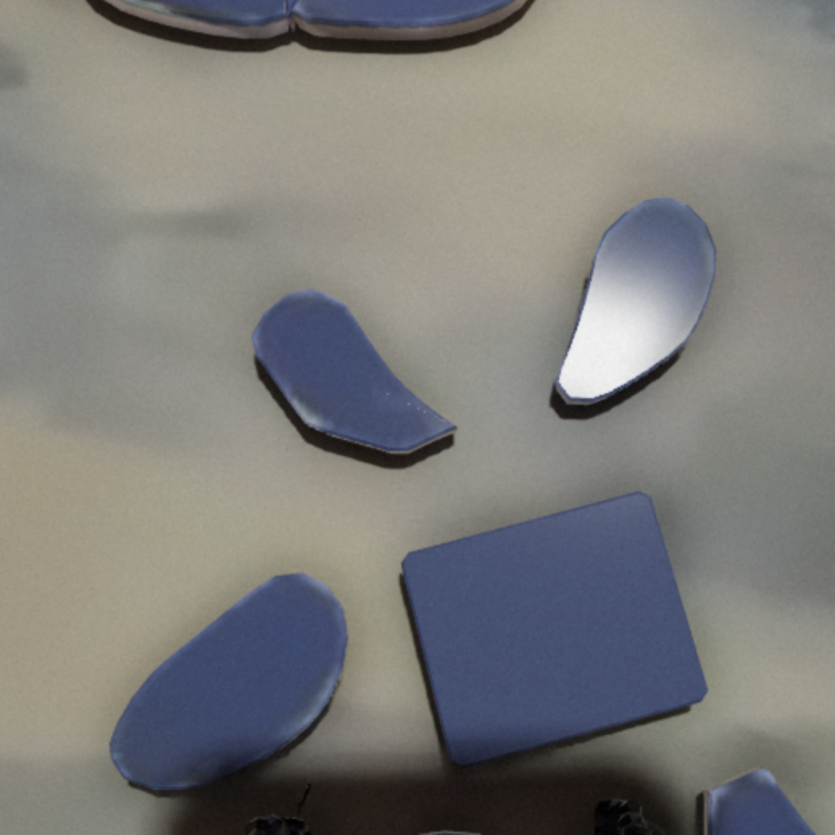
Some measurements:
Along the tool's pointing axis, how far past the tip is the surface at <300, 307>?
approximately 3 centimetres
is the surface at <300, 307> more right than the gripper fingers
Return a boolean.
false
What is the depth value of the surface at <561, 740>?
approximately 10 centimetres
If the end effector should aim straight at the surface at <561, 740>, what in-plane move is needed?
right 1 centimetre; up 1 centimetre
